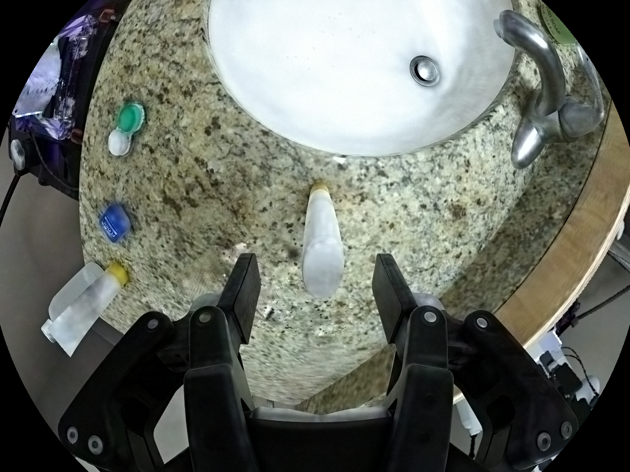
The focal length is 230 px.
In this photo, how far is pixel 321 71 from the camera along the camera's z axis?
10.02 inches

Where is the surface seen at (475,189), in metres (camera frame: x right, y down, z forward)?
(0.179, -0.052, 0.204)

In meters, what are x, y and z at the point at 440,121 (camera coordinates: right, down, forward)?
(0.190, -0.175, 0.275)

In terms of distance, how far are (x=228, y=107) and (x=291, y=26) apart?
0.576 feet

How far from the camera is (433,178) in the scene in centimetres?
20.1

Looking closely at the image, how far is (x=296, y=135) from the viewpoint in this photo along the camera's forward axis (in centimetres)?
23.1

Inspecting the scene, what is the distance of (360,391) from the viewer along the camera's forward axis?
0.312 metres

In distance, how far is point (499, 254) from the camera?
211 millimetres

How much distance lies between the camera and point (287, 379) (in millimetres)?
381

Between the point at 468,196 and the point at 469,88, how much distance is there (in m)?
0.212

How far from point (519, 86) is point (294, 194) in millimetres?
298

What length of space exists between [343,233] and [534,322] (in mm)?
226

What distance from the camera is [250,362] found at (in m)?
0.354

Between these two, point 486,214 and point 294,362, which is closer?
point 486,214

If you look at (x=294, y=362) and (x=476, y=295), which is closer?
(x=476, y=295)

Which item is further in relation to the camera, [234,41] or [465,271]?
[465,271]

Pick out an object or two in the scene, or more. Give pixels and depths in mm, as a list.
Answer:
- blue dental floss box (118, 221): 205 mm
- large white tube (91, 297): 187 mm

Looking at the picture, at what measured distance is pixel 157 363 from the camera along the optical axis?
6.1 cm
